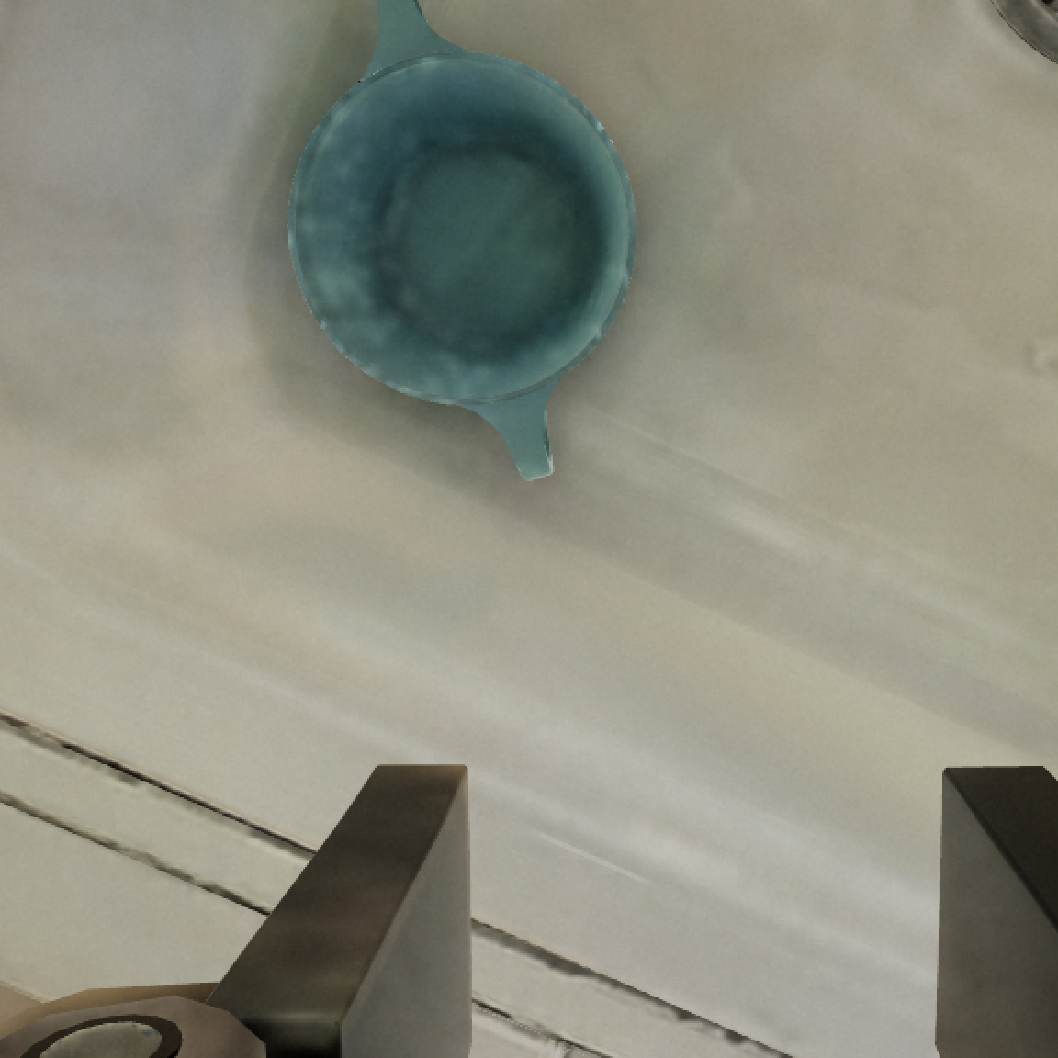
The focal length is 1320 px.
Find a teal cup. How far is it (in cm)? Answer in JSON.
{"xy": [495, 278], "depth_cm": 43.3}
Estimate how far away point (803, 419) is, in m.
0.445
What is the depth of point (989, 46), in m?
0.428
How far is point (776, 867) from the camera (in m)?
0.271
